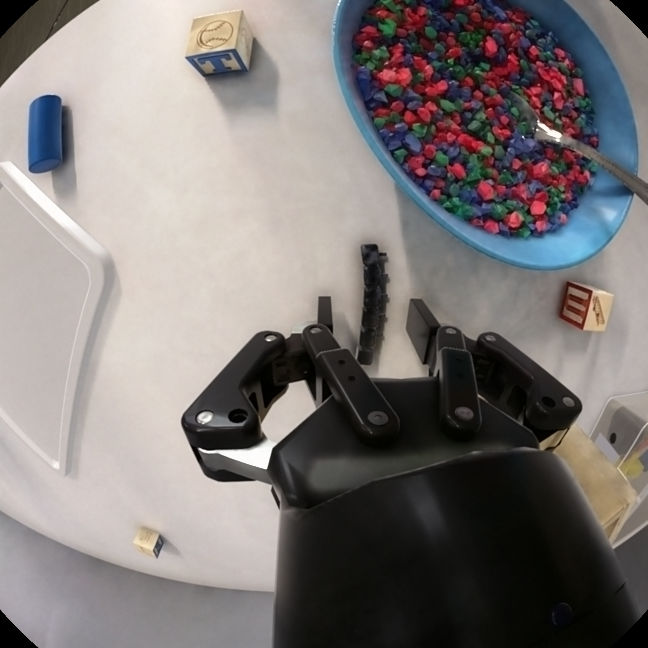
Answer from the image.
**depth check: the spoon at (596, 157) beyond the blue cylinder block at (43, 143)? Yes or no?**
No.

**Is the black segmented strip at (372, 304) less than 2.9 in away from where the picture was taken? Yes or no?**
No.

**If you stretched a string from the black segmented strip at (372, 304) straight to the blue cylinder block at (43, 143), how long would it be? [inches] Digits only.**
10.2

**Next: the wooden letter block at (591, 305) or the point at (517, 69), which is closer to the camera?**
point at (517, 69)

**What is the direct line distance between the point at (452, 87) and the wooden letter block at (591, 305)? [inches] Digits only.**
6.5

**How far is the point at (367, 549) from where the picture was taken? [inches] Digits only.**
1.3

